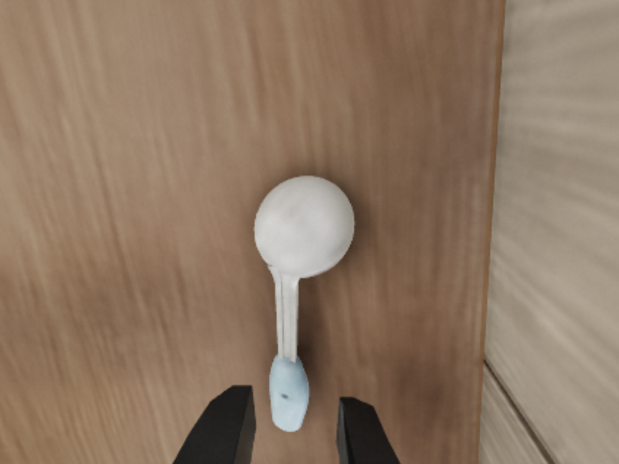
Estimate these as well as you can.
What distance separates the surface at (524, 30) from the camera? Say it as you would aloud.
Ninety millimetres.

The surface at (463, 366) — depth? Say it as you would aloud.
One hundred forty-one millimetres.

distance camera the surface at (88, 433)
Say it as you would aloud.
One hundred forty-nine millimetres.

From this vantage point, how far off is the surface at (212, 24)? Say it as you would aloud.
Ninety-five millimetres.

What's the as-the-crow-flies distance from the surface at (463, 366) to the surface at (88, 433)? Say it as you would aloud.
Two hundred one millimetres.

If I'm looking through this camera, how far away is the surface at (398, 212)? Say it as you would aloud.
One hundred seventeen millimetres.

How distant is the surface at (524, 30) from the surface at (398, 212)? Say it as you would aloud.
Seventy-seven millimetres.

